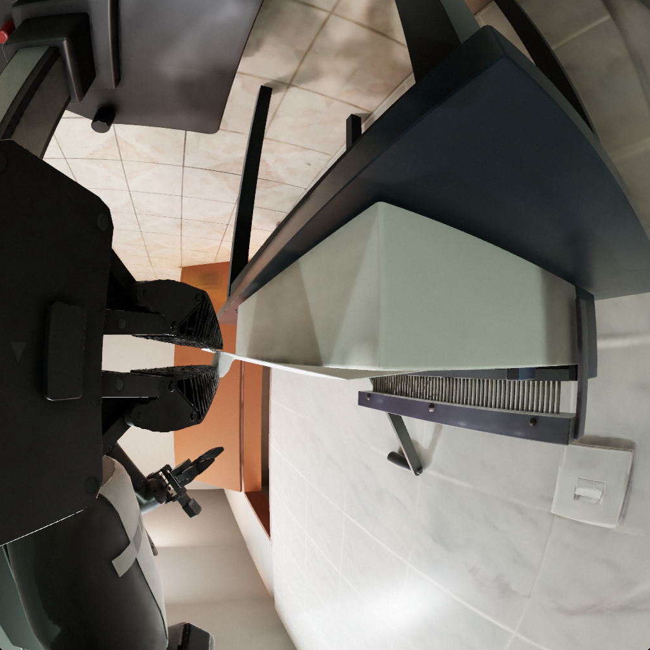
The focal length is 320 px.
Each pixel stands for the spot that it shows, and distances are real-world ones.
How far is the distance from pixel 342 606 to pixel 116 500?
105.9cm

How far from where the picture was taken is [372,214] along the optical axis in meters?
0.140

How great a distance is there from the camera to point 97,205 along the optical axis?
0.061m

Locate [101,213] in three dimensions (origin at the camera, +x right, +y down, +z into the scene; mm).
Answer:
(-57, -28, 63)

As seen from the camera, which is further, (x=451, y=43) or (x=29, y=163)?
(x=451, y=43)

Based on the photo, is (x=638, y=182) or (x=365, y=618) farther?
(x=365, y=618)

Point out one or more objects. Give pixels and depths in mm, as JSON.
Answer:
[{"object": "white wall switch rocker", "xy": [589, 490], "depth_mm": 288}]

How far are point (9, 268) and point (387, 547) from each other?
36.34 inches

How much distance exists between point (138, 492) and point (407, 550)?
69.7cm

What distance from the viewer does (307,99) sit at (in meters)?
0.876

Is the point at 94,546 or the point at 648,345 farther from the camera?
the point at 648,345

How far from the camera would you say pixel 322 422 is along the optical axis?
112.6 centimetres

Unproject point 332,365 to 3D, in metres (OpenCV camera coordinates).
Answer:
(0.004, 0.021, 0.166)

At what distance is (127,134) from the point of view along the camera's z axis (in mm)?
947

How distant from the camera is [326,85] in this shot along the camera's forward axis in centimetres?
80.8

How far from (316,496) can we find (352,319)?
1184 mm

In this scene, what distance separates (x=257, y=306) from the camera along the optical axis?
330mm

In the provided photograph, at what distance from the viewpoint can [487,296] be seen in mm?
165
